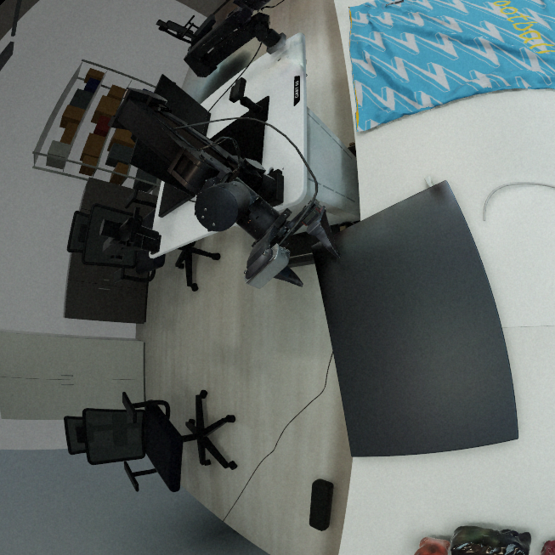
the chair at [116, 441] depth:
57.5 inches
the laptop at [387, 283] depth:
14.8 inches
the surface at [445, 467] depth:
11.0 inches
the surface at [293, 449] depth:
53.2 inches
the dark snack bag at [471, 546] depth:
6.9 inches
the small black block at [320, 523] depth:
41.4 inches
